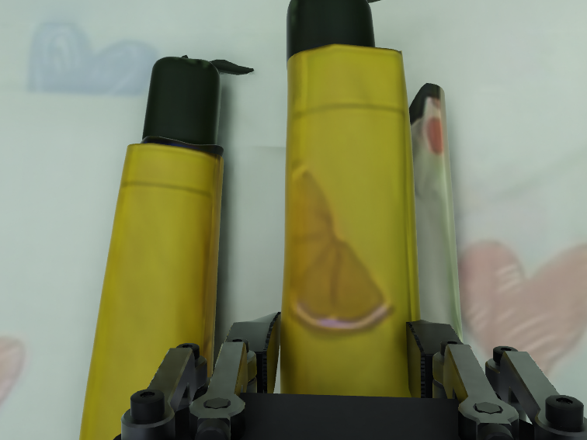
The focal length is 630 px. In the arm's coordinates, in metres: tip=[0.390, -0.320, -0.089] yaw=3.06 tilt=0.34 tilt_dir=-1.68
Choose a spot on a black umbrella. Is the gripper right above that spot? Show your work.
Black umbrella: at (186, 109)
Where the gripper would land: (337, 321)
Gap right in the image ≈ -0.072 m
Gap up in the image ≈ 0.104 m
Image right, in the arm's axes = (cos(yaw), sin(yaw)) = (cos(3.06), sin(3.06)) = (-0.997, 0.082)
Image up, in the arm's axes = (-sin(yaw), cos(yaw)) = (-0.082, -0.997)
Move = gap right · image right + gap up · image up = -0.072 · (-0.997, 0.082) + 0.104 · (-0.082, -0.997) = (0.063, -0.110) m
Goal = tip + move = (0.390, -0.320) + (0.063, -0.110) = (0.453, -0.430) m
Distance to move = √(0.063² + (-0.110)²) = 0.127 m
Lined up (within 0.02 m)? 0.127 ≥ 0.02, so no
